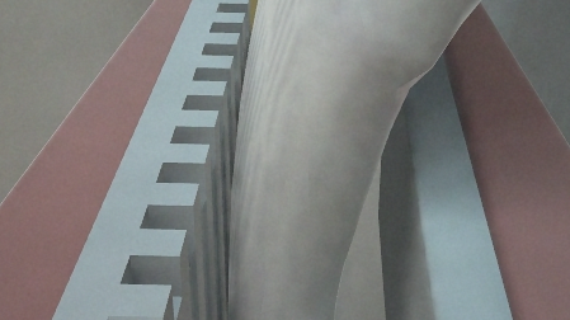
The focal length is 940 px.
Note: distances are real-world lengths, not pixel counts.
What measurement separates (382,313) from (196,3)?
0.040m

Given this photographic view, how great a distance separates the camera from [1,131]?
0.252 m

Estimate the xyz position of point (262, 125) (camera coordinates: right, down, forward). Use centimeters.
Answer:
(-0.1, -0.2, 4.6)

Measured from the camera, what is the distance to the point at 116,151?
0.047m

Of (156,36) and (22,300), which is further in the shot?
(156,36)

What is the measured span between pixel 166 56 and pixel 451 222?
0.078 feet

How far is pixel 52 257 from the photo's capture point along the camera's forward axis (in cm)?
3.9

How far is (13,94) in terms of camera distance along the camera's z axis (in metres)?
0.248

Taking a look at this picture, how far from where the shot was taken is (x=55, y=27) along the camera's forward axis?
0.242 metres

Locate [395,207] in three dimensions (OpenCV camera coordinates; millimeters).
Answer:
(7, 3, 58)

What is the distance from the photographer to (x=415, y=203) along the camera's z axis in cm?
4.4

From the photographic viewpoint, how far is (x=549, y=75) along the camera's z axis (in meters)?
0.123

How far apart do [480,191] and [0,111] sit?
0.222 m

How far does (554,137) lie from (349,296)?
4.0cm

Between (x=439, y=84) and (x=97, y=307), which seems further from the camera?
(x=439, y=84)

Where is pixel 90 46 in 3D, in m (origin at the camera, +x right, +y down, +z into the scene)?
(-0.051, -0.030, 0.249)

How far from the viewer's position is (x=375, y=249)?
104mm

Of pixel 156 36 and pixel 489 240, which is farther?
pixel 156 36

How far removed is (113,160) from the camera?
0.046 metres
